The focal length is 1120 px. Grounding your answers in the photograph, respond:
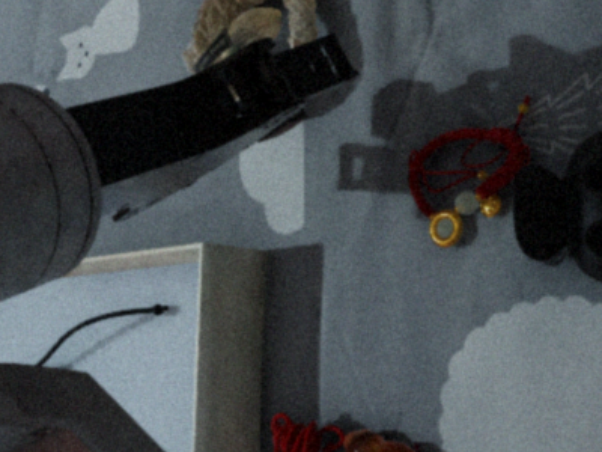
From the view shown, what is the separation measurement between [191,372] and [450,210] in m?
0.15

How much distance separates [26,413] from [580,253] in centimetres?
17.5

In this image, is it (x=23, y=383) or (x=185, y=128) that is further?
(x=185, y=128)

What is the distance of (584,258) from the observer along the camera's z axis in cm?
34.8

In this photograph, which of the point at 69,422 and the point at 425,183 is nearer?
the point at 69,422

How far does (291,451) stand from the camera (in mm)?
435

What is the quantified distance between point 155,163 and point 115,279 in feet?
0.69

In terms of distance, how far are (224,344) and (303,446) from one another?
55 millimetres

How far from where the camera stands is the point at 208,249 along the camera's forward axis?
0.46 meters

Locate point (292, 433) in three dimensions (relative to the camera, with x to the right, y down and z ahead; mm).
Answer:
(-3, 79, 433)

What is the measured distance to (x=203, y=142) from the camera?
1.166 feet

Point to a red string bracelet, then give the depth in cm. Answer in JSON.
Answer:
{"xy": [440, 225], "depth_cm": 41.6}

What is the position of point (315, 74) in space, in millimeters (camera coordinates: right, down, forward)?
(5, -52, 387)

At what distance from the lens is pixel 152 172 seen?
336 millimetres

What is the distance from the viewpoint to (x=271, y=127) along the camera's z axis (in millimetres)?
380

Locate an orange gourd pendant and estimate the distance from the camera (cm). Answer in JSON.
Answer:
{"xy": [307, 445], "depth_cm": 42.7}

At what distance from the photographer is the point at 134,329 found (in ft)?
1.71

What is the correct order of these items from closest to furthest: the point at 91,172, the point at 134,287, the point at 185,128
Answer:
the point at 91,172 < the point at 185,128 < the point at 134,287

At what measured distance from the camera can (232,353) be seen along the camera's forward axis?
1.506ft
